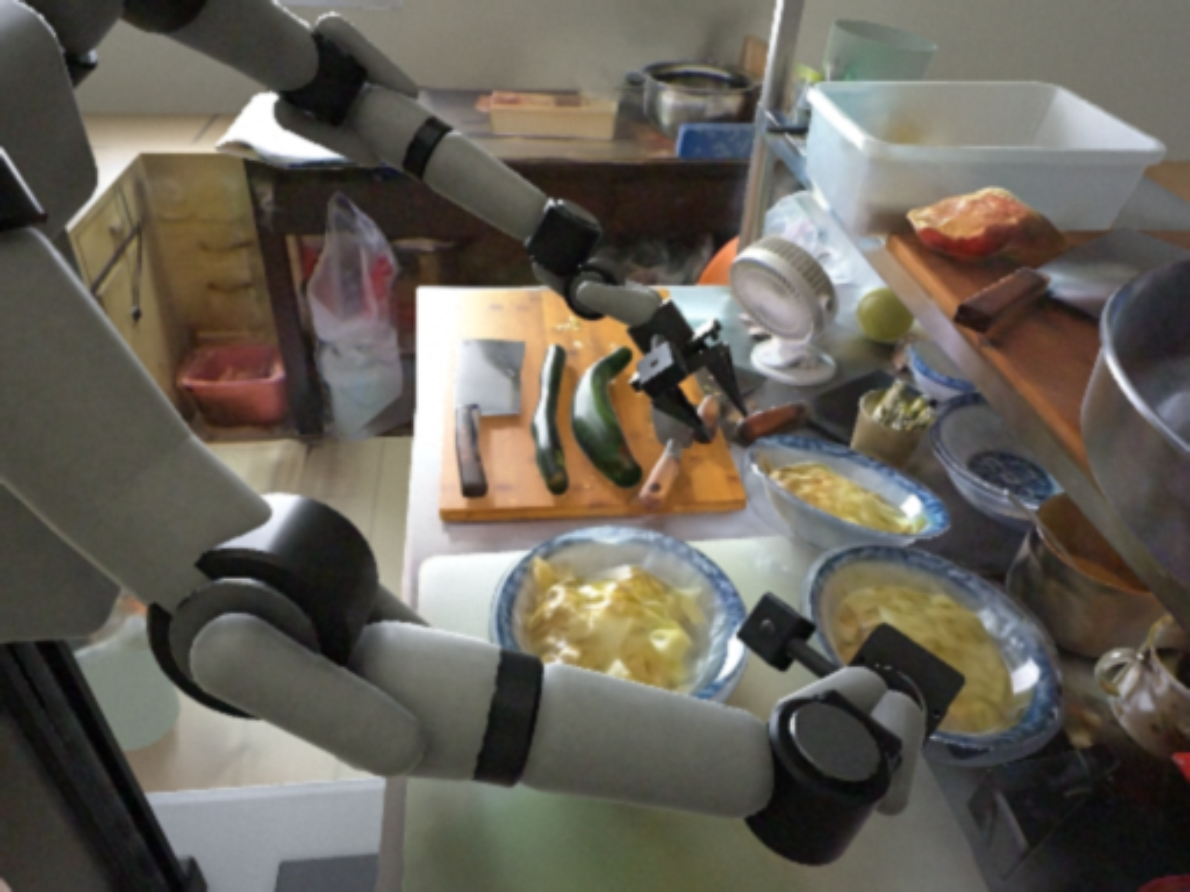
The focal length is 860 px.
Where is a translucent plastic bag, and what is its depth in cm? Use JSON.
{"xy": [356, 298], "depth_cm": 196.1}
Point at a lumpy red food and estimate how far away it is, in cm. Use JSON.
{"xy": [1012, 221], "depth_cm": 73.3}
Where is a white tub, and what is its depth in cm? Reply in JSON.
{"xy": [893, 152], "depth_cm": 79.0}
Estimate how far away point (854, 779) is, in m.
0.41
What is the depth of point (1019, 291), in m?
0.69
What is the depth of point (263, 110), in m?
1.82
